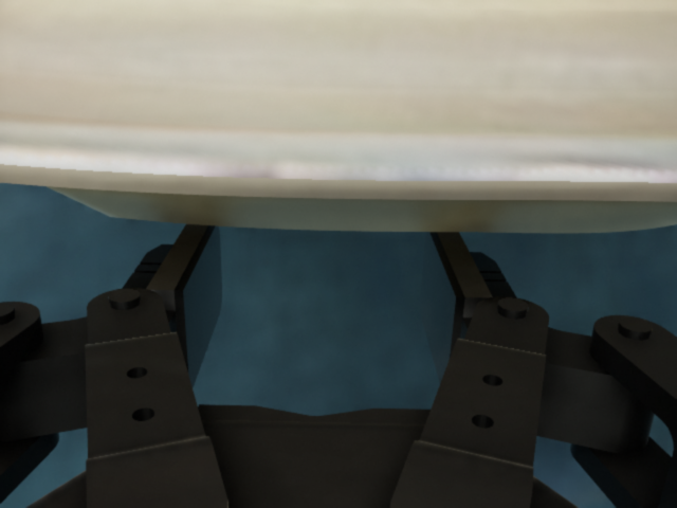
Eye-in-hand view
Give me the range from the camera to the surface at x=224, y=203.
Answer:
4.9in.
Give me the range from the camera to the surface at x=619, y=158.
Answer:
3.6in.
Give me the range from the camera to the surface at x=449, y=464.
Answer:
2.6in.
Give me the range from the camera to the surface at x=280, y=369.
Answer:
8.1in.
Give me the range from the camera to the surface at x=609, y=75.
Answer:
3.9in.
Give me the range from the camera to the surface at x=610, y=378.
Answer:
4.2in.
